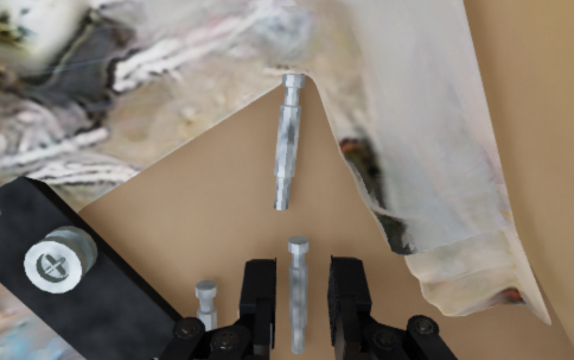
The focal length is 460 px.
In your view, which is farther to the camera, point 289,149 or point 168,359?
point 289,149

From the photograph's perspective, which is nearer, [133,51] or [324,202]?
[133,51]

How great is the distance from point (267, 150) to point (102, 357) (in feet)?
0.261

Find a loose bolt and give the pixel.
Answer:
(298,341)

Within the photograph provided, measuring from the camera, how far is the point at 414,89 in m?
0.094

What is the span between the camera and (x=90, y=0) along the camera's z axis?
110mm

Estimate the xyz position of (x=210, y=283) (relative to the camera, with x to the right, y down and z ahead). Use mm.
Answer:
(-23, 32, 142)

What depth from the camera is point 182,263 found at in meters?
0.143

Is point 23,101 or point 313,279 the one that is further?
point 313,279

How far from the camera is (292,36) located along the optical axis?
0.401ft

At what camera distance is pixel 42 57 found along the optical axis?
11.2 cm

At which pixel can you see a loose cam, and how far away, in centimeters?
(45,263), 12.2 centimeters

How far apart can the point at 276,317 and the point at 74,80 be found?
9.1 centimetres

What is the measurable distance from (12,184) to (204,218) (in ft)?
0.171

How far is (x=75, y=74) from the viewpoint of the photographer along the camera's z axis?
11.4 cm

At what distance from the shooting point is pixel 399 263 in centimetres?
14.3

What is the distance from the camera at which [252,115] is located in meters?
0.130

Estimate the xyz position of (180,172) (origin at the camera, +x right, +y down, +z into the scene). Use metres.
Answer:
(-0.031, -0.002, 0.135)

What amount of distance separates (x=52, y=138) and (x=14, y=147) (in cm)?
1.1
